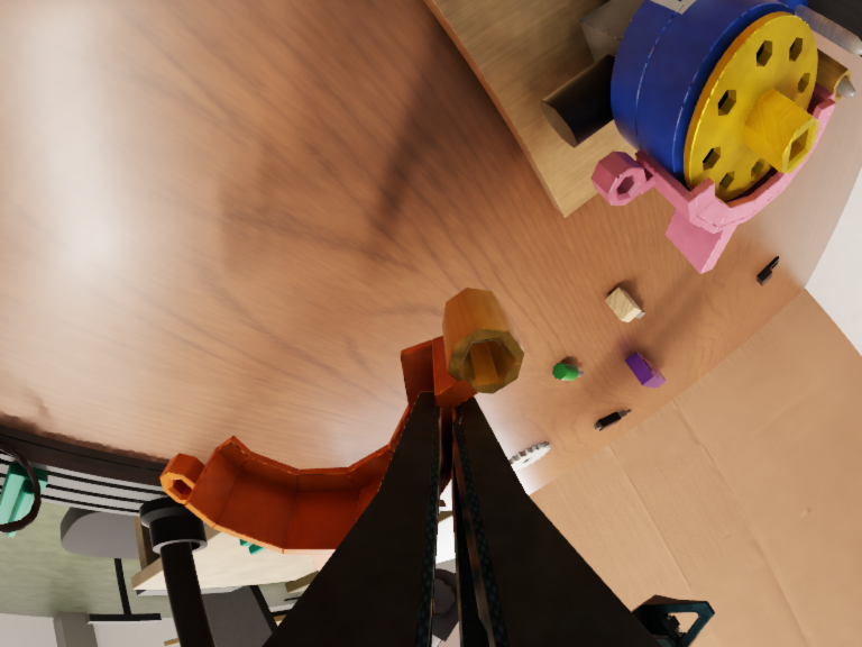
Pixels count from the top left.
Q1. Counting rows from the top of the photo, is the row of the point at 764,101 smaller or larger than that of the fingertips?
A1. smaller

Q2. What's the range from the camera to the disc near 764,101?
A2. 9 centimeters

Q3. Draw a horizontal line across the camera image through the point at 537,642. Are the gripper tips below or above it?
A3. above

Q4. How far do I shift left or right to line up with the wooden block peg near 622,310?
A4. 13 centimeters right

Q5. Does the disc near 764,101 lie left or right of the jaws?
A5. right

